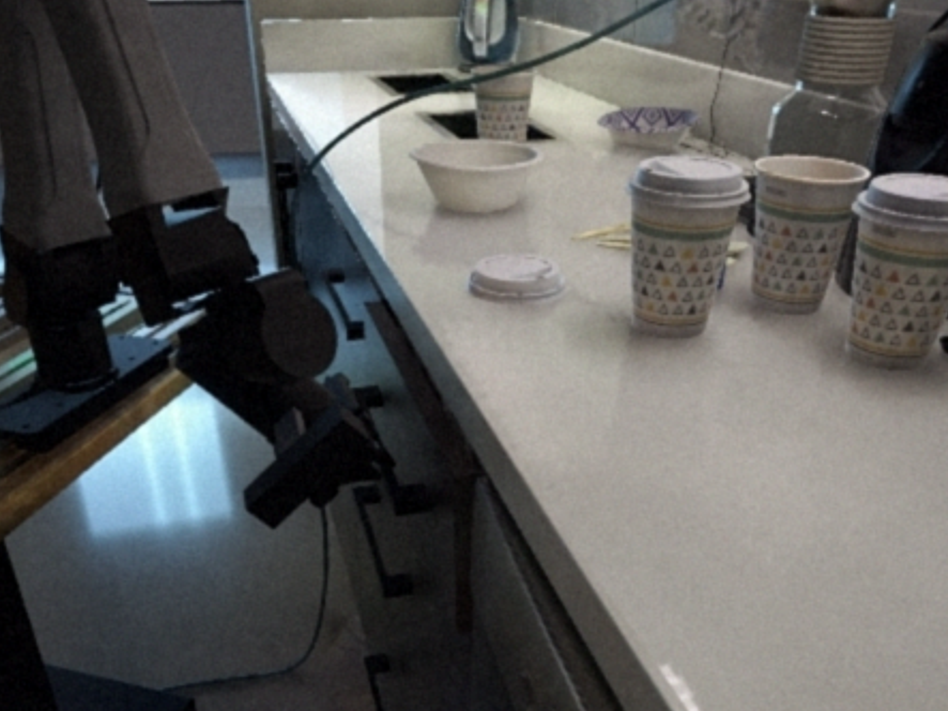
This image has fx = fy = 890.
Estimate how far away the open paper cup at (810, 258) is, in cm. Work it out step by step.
Real span ≈ 13.3 cm
Edge pixels: (809, 314), (812, 156)
Span in the image = √((812 − 809)² + (314 − 156)²) = 158 px
Depth = focal length × real span ÷ span in the image = 890 × 13.3 ÷ 158 = 74.9 cm
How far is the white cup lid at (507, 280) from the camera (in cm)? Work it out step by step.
Real span ≈ 8.6 cm
Edge pixels: (468, 280), (564, 280)
Span in the image = 564 − 468 = 96 px
Depth = focal length × real span ÷ span in the image = 890 × 8.6 ÷ 96 = 79.7 cm
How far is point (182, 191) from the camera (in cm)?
58.1
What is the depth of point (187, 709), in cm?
132.3
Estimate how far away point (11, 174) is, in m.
0.677
